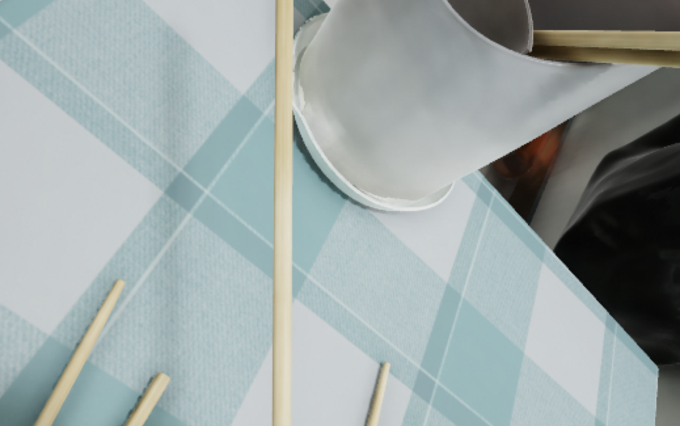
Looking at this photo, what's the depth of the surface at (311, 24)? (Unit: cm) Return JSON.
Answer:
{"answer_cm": 30.0}
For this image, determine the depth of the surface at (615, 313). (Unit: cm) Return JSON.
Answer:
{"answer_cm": 51.1}
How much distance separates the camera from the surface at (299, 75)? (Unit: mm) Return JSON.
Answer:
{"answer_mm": 291}
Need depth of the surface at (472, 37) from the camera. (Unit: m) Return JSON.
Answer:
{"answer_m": 0.203}
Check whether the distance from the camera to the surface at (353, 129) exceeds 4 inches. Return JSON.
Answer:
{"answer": true}
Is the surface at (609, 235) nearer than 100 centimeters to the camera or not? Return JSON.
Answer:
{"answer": true}
